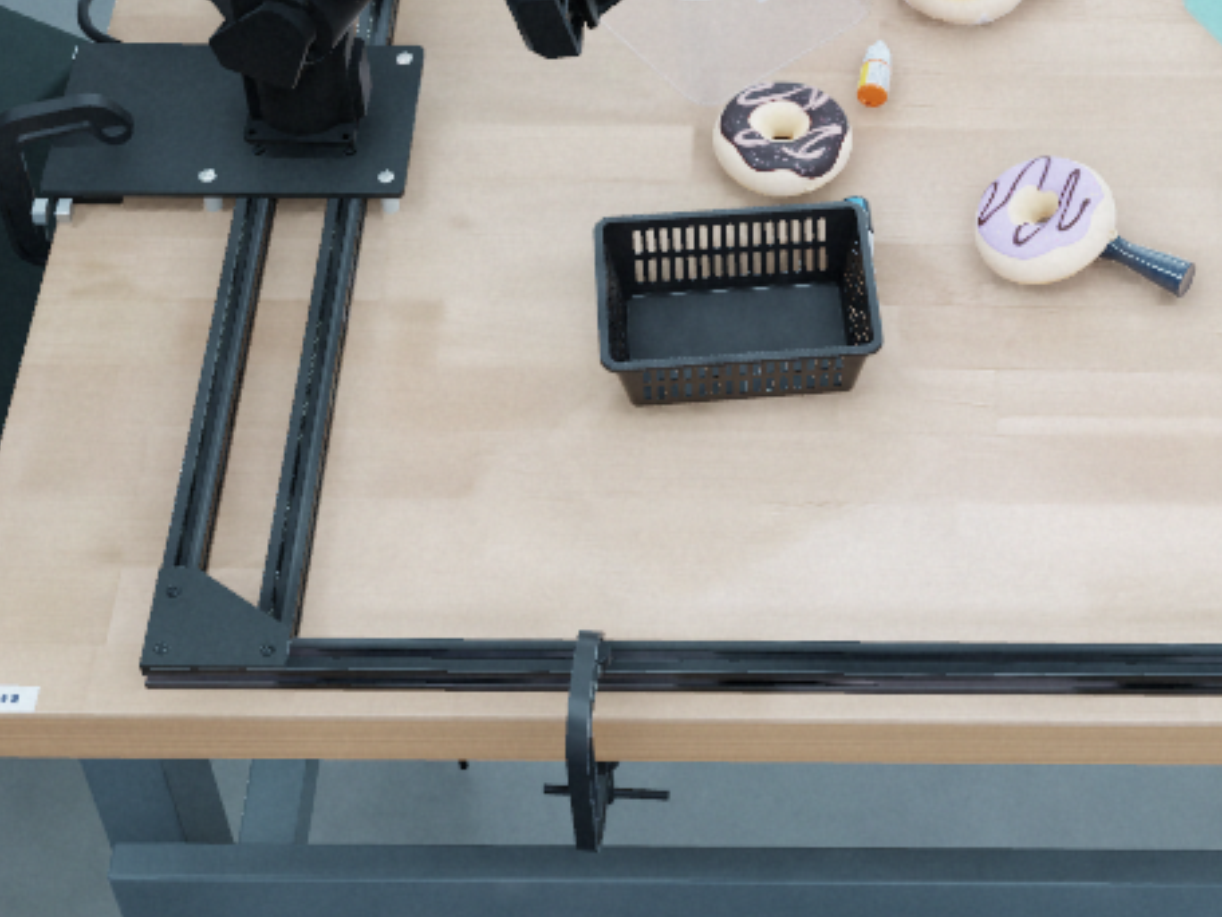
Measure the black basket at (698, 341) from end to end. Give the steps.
True span ≈ 15.3 cm
Edges: (597, 313), (875, 294)
Apparent span = √((875 − 597)² + (313 − 294)²) = 279 px
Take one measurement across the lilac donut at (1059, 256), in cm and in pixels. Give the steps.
True span ≈ 8.2 cm
Edges: (980, 252), (1109, 187)
Apparent span = √((1109 − 980)² + (252 − 187)²) = 144 px
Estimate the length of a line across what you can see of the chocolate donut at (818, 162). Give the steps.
True span ≈ 8.2 cm
Edges: (713, 138), (852, 138)
Apparent span = 852 − 713 = 139 px
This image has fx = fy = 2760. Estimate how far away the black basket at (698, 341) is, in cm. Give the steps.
Distance = focal length × true span / apparent span = 2760 × 15.3 / 279 = 151.4 cm
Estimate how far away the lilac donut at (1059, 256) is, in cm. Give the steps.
Distance = focal length × true span / apparent span = 2760 × 8.2 / 144 = 157.2 cm
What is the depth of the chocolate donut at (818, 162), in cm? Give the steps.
Distance = focal length × true span / apparent span = 2760 × 8.2 / 139 = 162.8 cm
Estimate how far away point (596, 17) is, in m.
1.448
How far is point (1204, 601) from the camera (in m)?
1.450
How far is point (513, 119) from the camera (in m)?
1.685
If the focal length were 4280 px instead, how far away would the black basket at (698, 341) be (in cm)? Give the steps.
Distance = focal length × true span / apparent span = 4280 × 15.3 / 279 = 234.7 cm
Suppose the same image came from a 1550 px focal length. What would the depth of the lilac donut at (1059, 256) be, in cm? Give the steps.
Distance = focal length × true span / apparent span = 1550 × 8.2 / 144 = 88.3 cm
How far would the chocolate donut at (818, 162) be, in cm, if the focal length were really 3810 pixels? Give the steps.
Distance = focal length × true span / apparent span = 3810 × 8.2 / 139 = 224.8 cm
